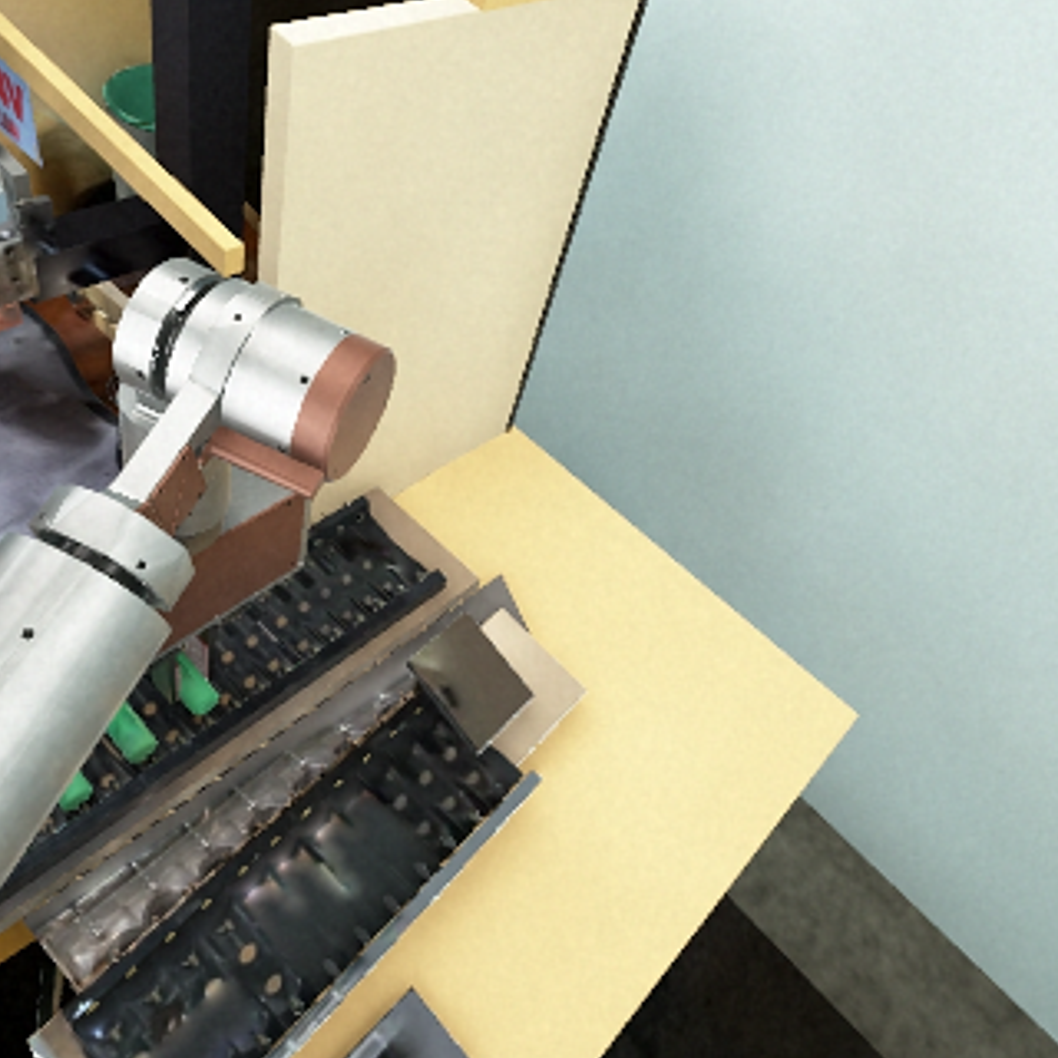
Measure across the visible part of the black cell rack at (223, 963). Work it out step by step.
Physical span ≈ 11.0 cm
Edge pixels: (260, 823), (387, 951)
Apparent span = √((387 - 260)² + (951 - 823)²) = 180 px
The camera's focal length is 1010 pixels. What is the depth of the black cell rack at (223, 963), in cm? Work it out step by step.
Distance from the camera = focal length × physical span / apparent span = 1010 × 11.0 / 180 = 61.7 cm
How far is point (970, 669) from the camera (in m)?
1.302
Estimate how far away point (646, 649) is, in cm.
85.1
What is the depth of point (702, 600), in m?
0.901
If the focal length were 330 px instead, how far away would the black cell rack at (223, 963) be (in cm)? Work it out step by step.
Distance from the camera = focal length × physical span / apparent span = 330 × 11.0 / 180 = 20.2 cm
